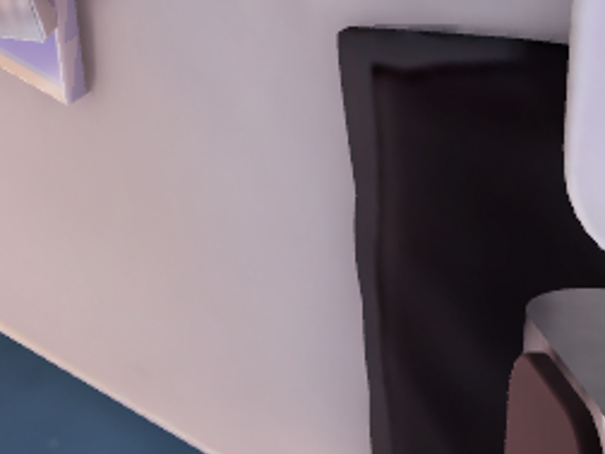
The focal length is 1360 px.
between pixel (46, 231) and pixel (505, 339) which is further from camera pixel (46, 231)
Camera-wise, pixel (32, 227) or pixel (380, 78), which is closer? pixel (380, 78)
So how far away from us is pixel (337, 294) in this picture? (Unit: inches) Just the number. 13.0
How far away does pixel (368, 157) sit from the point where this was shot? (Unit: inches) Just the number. 11.4
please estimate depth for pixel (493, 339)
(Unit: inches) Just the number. 11.4
